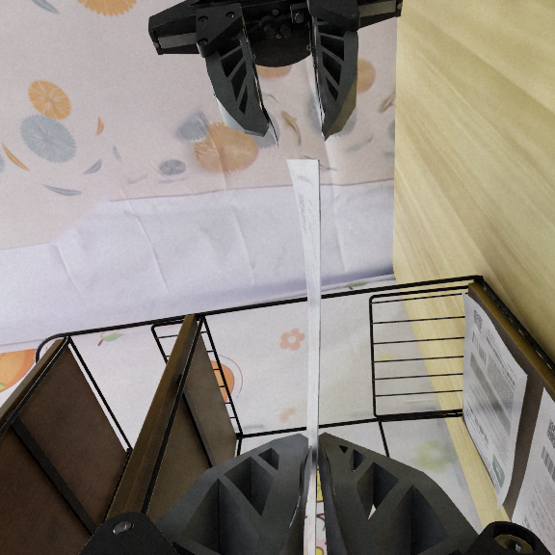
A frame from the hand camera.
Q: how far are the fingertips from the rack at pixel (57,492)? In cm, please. 36.9 cm
